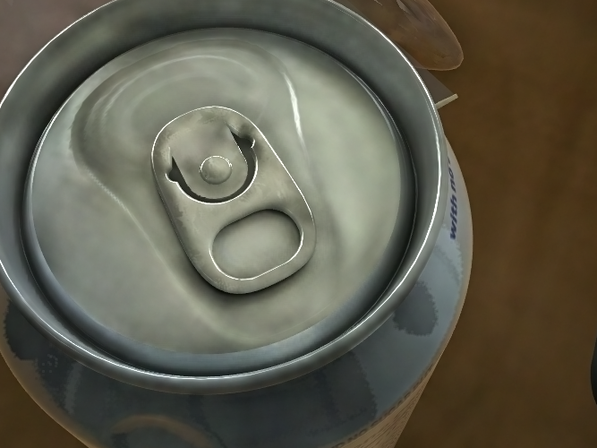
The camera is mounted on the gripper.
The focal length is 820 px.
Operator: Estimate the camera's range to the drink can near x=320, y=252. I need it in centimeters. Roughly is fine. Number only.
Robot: 9
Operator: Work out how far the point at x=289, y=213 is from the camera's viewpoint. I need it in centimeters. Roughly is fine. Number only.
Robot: 9
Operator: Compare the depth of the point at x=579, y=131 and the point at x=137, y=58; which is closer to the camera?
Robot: point at x=137, y=58
